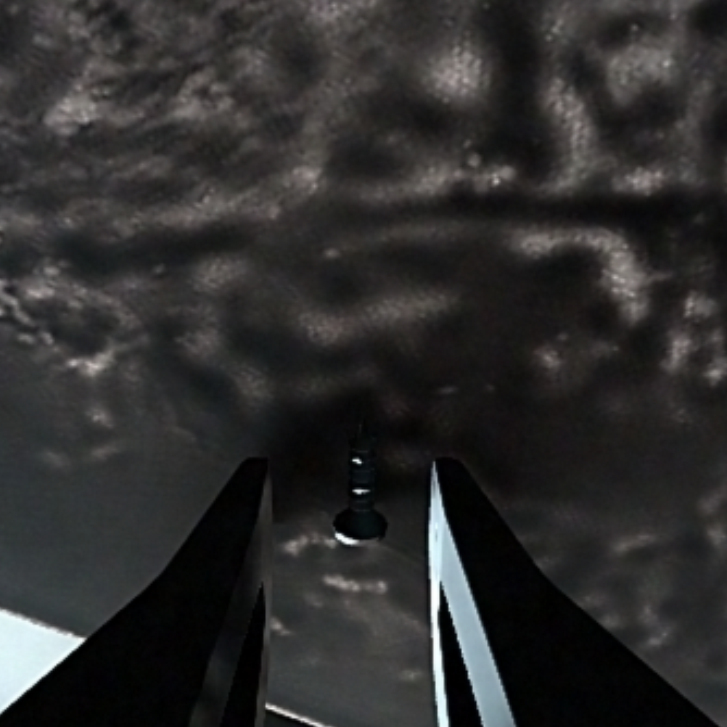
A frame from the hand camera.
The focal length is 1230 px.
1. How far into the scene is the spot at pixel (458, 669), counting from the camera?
Estimated at 136 mm.
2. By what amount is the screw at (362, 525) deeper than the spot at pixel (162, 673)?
Close to 49 mm.
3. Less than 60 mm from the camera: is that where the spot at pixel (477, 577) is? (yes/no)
No
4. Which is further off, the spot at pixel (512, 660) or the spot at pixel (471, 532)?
The spot at pixel (471, 532), by depth.
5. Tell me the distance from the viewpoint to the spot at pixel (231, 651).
Close to 113 mm.
